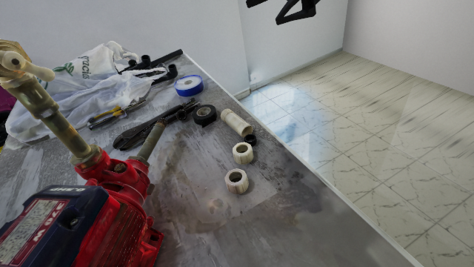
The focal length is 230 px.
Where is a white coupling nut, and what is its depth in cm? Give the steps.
Position in the image: (249, 153)
Edge pixels: (240, 142), (245, 163)
Size in the image = √((245 - 240)² + (163 - 142)²) = 22 px
Actual size ≈ 4.2 cm
Distance from the camera = focal length · actual size / size in the image = 230 · 4.2 / 22 = 43.9 cm
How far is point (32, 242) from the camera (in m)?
0.22
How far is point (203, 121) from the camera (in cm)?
54.5
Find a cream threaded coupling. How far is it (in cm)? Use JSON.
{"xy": [235, 125], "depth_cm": 50.3}
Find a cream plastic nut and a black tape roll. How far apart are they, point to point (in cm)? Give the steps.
Cream plastic nut: at (234, 189), depth ≈ 39.1 cm
Black tape roll: at (212, 115), depth ≈ 55.5 cm
Difference in the image plane ≈ 14.6 cm
Depth difference = 55.5 - 39.1 = 16.4 cm
Straight-line distance = √(difference in the image plane² + depth difference²) = √(14.6² + 16.4²) = 22.0 cm
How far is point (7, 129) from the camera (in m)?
0.59
